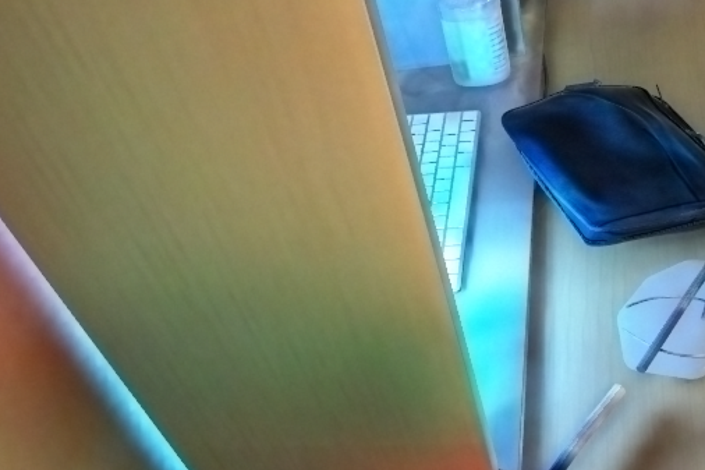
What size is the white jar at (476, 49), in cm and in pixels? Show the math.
True size ≈ 7.4 cm
Opposite edges: (472, 21), (483, 84)
Size in the image = √((483 − 472)² + (84 − 21)²) = 64 px
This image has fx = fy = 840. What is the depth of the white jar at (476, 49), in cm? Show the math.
Depth = focal length × true size / size in the image = 840 × 7.4 / 64 = 97.1 cm
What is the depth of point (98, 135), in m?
0.42
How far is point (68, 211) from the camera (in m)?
0.46
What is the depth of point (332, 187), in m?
0.42
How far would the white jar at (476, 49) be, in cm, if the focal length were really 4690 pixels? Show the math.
Depth = focal length × true size / size in the image = 4690 × 7.4 / 64 = 542.3 cm
